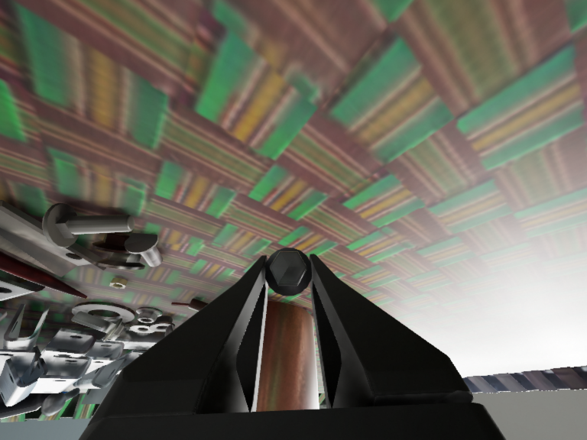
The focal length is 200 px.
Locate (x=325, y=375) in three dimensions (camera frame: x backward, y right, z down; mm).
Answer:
(-81, 13, 63)

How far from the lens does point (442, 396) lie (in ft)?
0.121

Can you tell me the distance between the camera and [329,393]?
0.253 feet

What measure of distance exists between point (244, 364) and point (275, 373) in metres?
0.120

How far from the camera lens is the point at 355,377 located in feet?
0.147

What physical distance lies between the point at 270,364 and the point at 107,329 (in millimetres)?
192

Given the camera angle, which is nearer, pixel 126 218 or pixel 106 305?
pixel 126 218

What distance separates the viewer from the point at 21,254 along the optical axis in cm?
13.3

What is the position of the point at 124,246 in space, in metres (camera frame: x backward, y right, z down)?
(-0.133, -0.112, 0.017)

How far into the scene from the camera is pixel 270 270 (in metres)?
0.102

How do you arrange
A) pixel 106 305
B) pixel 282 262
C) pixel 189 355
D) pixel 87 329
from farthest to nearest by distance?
pixel 87 329
pixel 106 305
pixel 282 262
pixel 189 355

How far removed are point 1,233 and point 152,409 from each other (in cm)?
18.1

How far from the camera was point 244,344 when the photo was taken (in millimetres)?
87

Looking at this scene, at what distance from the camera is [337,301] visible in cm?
6.3

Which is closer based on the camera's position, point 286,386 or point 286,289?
point 286,289

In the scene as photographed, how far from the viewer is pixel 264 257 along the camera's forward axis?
10.7cm

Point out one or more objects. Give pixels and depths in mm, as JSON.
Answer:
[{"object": "bracket", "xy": [8, 375], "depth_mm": 195}, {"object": "grey bolt", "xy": [152, 258], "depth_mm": 145}, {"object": "dark grey metal hardware", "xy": [282, 273], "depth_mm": 95}, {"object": "dark red screwdriver", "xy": [24, 270], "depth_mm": 148}]
